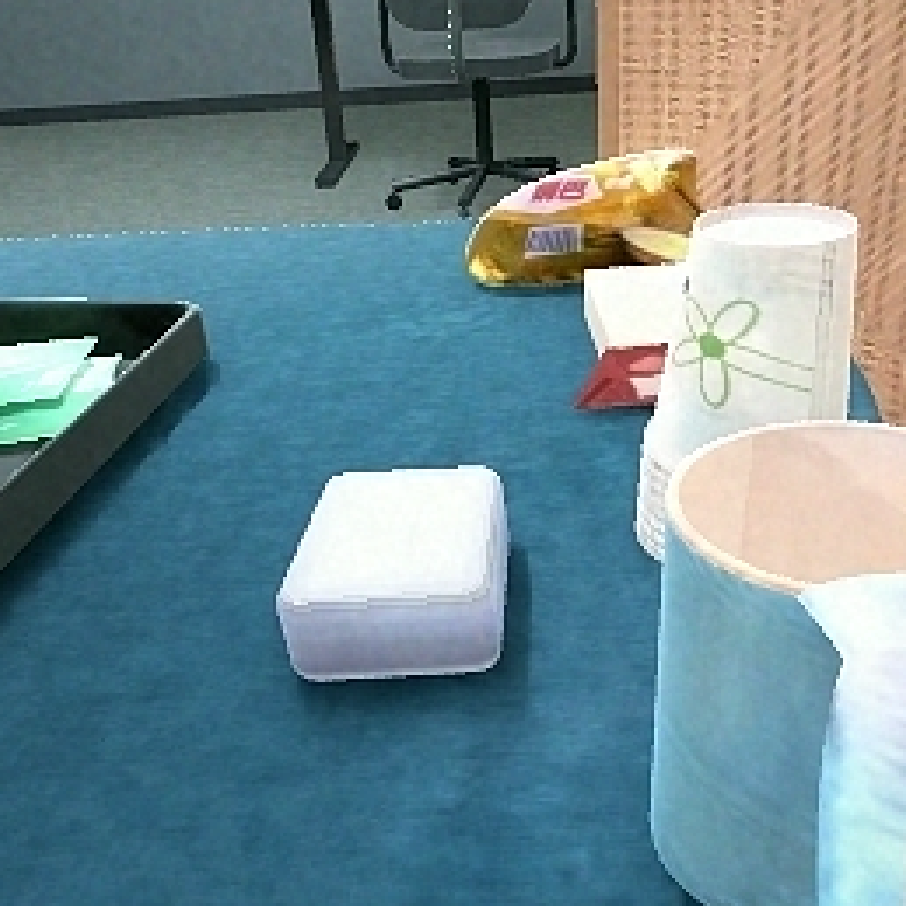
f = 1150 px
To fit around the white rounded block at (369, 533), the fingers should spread 7.3 centimetres.
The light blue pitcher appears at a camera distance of 24.5 centimetres.
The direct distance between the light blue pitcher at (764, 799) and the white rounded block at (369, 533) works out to 17.6 centimetres.
